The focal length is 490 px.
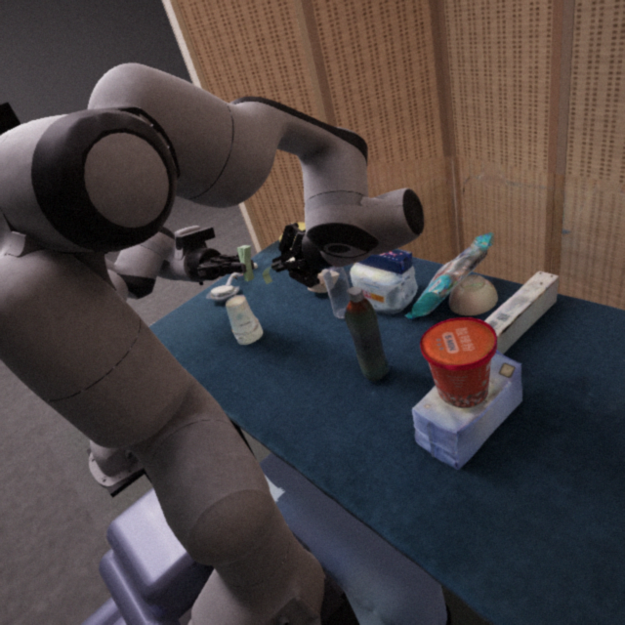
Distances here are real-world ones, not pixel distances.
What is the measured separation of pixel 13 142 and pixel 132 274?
2.489 feet

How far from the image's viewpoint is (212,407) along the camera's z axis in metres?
0.576

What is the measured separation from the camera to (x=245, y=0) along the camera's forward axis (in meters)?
1.693

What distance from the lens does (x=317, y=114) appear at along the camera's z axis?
1.825 metres

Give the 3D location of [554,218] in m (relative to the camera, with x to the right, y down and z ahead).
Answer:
(0.856, -0.334, 1.736)

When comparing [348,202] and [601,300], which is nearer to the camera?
[348,202]

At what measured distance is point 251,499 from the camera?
0.475 m

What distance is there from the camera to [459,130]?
1.937 meters

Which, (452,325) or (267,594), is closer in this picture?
(267,594)

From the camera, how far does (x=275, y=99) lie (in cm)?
187.4

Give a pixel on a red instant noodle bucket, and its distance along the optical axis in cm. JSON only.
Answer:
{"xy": [447, 386], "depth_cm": 81.5}

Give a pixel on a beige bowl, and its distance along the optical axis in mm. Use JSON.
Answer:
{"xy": [471, 298], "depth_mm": 1149}

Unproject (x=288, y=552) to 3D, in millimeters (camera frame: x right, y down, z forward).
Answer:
(-32, 323, 660)

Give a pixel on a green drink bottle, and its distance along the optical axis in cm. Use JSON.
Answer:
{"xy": [362, 335], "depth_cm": 97.6}

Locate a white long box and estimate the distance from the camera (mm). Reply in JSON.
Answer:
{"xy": [524, 310], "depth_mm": 1022}

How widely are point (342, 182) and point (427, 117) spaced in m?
1.444

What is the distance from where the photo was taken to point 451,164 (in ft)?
6.763

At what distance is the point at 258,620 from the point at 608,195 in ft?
5.058

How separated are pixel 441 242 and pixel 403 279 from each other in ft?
3.815

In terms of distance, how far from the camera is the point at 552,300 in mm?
1100

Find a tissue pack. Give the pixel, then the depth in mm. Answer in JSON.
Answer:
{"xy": [464, 426], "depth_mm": 809}

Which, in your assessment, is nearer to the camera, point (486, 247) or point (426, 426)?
point (426, 426)
